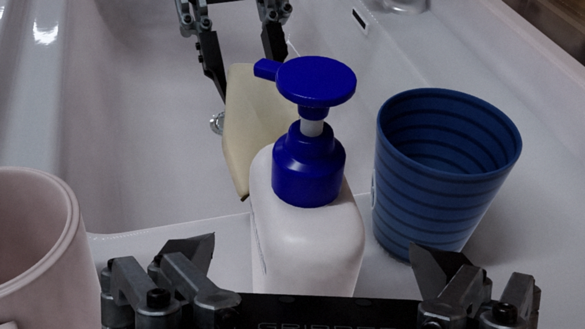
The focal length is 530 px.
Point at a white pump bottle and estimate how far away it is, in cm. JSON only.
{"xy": [297, 180], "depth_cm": 21.0}
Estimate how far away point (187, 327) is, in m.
0.12
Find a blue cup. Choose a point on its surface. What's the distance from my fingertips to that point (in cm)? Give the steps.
Where the fingertips would meet: at (310, 239), depth ≈ 23.6 cm
Blue cup: at (444, 175), depth ≈ 27.8 cm
Ahead = object depth − fingertip depth = 27.8 − 23.6 = 4.2 cm
Right of the fingertips ≈ 7.1 cm
Down from the fingertips ≈ -2.7 cm
Distance = √(ahead² + right² + down²) = √(4.2² + 7.1² + (-2.7)²) = 8.7 cm
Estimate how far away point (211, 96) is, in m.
0.72
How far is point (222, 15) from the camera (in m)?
0.85
